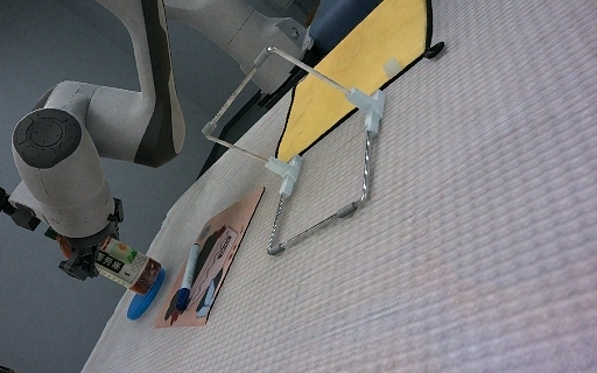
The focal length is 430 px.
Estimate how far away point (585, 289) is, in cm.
18.5
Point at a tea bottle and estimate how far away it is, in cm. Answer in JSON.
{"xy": [138, 268], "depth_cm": 74.2}
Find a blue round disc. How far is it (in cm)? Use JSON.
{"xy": [135, 309], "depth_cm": 75.0}
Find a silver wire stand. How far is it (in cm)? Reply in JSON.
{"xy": [281, 168], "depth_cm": 53.2}
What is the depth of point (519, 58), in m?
0.323
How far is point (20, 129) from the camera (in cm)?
46.8
